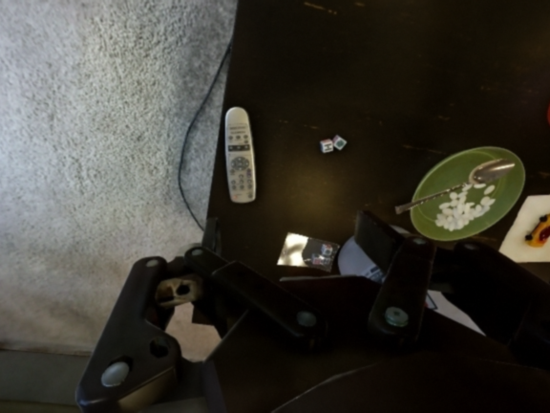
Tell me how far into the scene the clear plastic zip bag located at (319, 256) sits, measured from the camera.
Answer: 54.1 centimeters
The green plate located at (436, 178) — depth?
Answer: 50.1 centimeters
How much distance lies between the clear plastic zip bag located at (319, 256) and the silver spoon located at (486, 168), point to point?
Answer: 32.5 centimeters
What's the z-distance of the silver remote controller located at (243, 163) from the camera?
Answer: 42.1 centimeters
